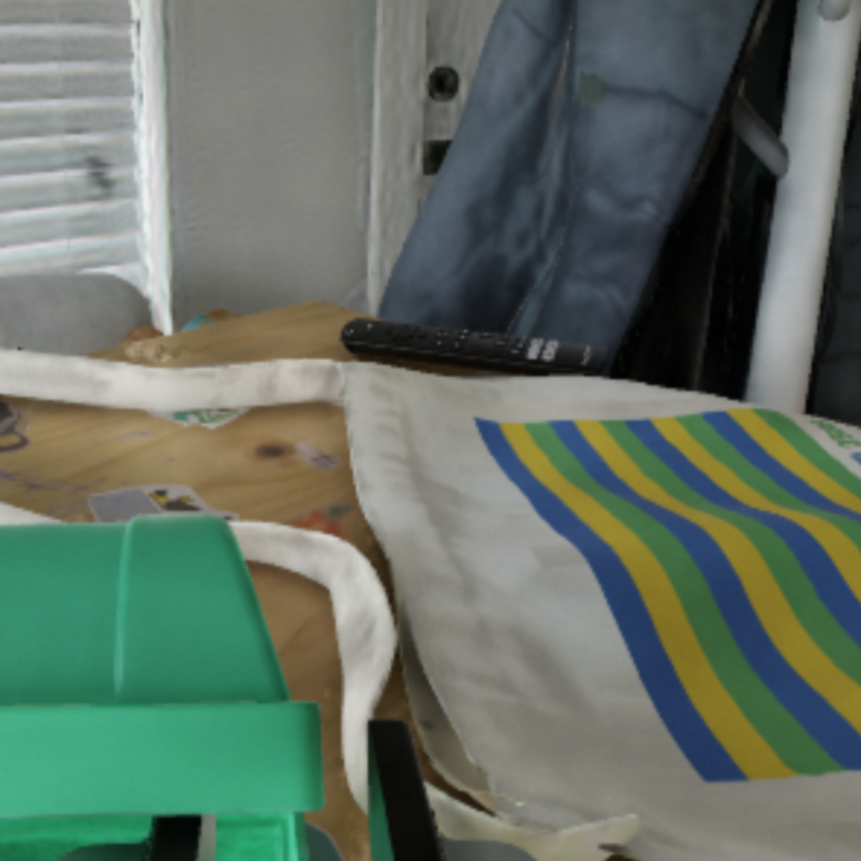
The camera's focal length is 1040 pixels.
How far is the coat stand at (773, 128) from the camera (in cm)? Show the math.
Actual size ~ 7.0 cm
Opposite edges: (732, 122), (842, 140)
Apparent size = sqrt((842 - 732)**2 + (140 - 122)**2) = 111 px
Depth = focal length * actual size / apparent size = 1040 * 7.0 / 111 = 65.6 cm
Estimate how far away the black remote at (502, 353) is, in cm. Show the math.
Actual size ~ 15.4 cm
Opposite edges: (341, 335), (606, 365)
Apparent size = sqrt((606 - 341)**2 + (365 - 335)**2) = 267 px
Depth = focal length * actual size / apparent size = 1040 * 15.4 / 267 = 60.0 cm
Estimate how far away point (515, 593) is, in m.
0.354
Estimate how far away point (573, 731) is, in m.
0.292
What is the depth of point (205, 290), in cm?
181.7
